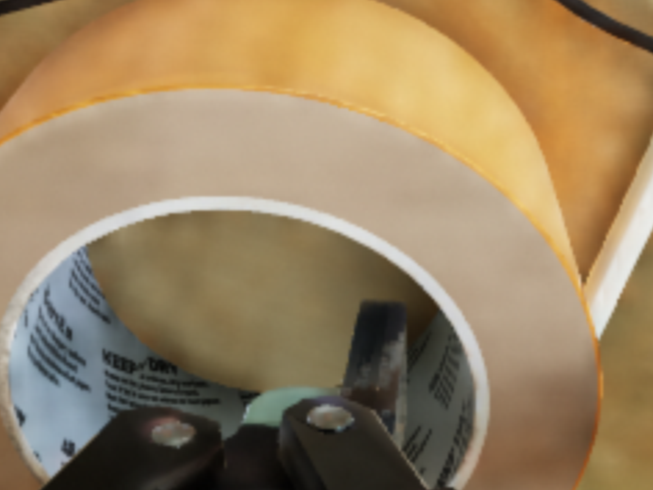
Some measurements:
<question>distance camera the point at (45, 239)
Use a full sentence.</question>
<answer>The distance between the lens and the point at (45, 239) is 160 millimeters.</answer>
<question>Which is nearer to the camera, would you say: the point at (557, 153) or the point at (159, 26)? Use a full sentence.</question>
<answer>From the camera's viewpoint, the closer of the point at (557, 153) and the point at (159, 26) is the point at (159, 26).</answer>
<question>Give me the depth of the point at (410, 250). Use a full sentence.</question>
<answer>The z-distance from the camera to the point at (410, 250) is 157 millimeters.</answer>
